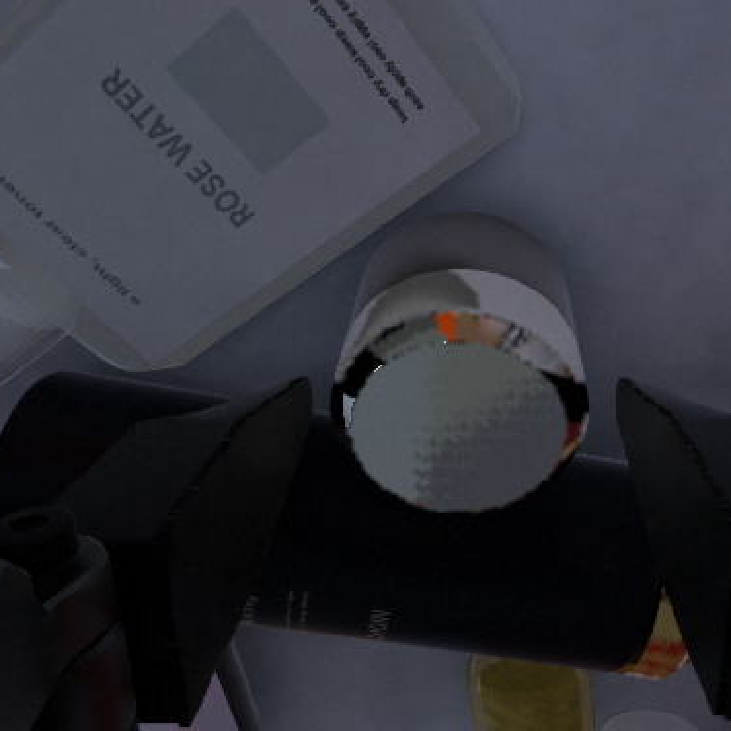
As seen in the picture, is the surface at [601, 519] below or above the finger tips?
Below
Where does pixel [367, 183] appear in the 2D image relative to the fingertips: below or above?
Above
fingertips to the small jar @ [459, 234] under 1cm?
No
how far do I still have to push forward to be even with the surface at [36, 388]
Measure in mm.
About 10mm
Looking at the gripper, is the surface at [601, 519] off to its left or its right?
Right
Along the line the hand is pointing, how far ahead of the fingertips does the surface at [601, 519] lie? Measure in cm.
About 0.6cm
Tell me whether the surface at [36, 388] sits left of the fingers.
Yes
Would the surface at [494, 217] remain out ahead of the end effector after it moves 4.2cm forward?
No
